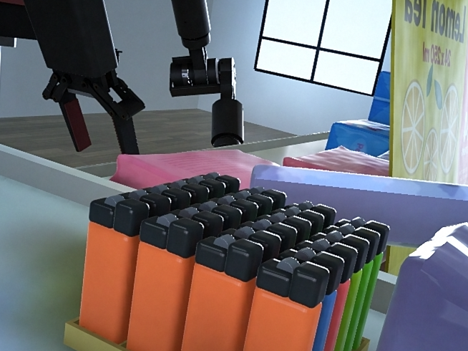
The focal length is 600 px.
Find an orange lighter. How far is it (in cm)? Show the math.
Pixel: (280, 314)
Opposite edges: (246, 332), (311, 348)
Size in the image = √((311 − 246)² + (348 − 332)²) = 67 px
Real size ≈ 2.1 cm
Depth = focal length × real size ÷ size in the image = 600 × 2.1 ÷ 67 = 18.8 cm
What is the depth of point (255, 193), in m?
0.254
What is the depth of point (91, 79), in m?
0.706
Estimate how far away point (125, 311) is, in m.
0.215
